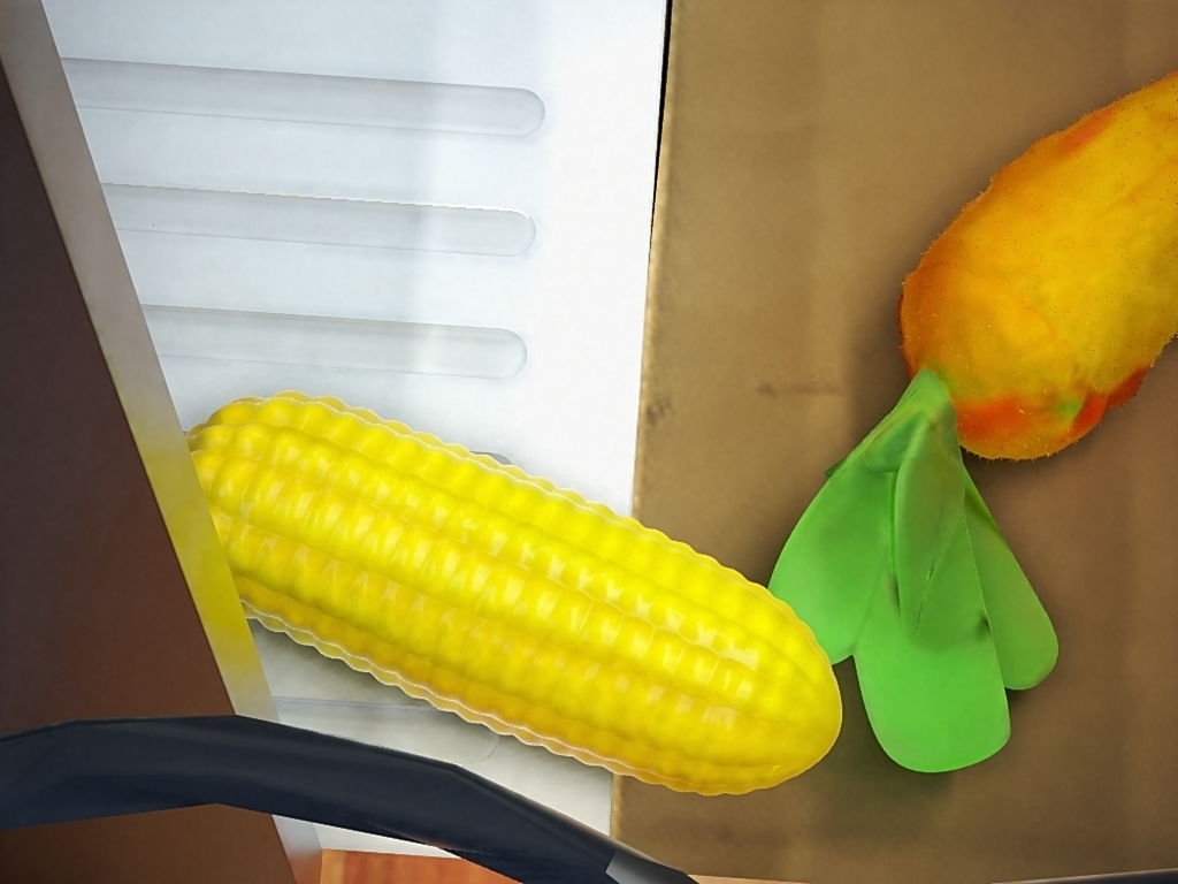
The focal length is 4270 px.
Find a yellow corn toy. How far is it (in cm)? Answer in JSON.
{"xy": [476, 640], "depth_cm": 54.0}
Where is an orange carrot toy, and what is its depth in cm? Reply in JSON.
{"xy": [903, 524], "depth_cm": 64.7}
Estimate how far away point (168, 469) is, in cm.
41.1
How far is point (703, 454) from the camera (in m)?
0.687
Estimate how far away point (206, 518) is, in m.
0.438
